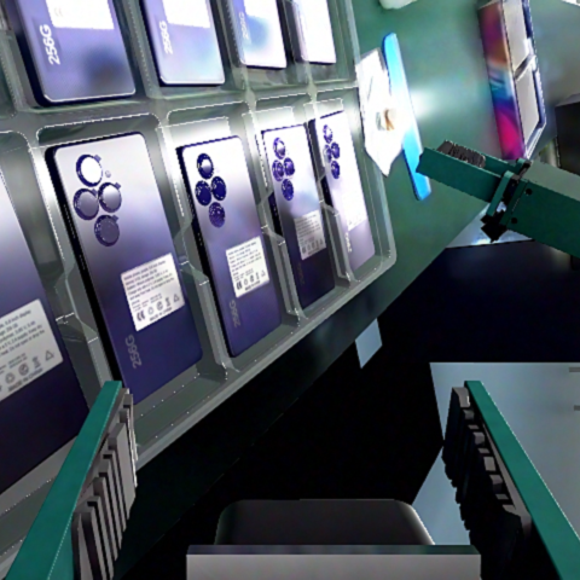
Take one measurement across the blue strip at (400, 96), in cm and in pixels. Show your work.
Real size ≈ 22.5 cm
Edges: (386, 36), (424, 198)
Size in the image = √((424 - 386)² + (198 - 36)²) = 166 px
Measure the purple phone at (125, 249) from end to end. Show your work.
Real size ≈ 16.3 cm
Edges: (91, 138), (167, 383)
Size in the image = √((167 - 91)² + (383 - 138)²) = 257 px
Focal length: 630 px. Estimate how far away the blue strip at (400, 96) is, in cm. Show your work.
Depth = focal length · real size / size in the image = 630 · 22.5 / 166 = 85.4 cm
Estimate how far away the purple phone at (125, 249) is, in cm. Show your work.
Depth = focal length · real size / size in the image = 630 · 16.3 / 257 = 40.0 cm
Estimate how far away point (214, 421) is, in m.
0.477
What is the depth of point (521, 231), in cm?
53.6
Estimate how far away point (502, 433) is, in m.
0.139
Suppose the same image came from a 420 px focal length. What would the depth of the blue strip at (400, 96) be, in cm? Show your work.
Depth = focal length · real size / size in the image = 420 · 22.5 / 166 = 56.9 cm
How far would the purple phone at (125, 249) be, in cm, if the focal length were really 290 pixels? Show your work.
Depth = focal length · real size / size in the image = 290 · 16.3 / 257 = 18.4 cm
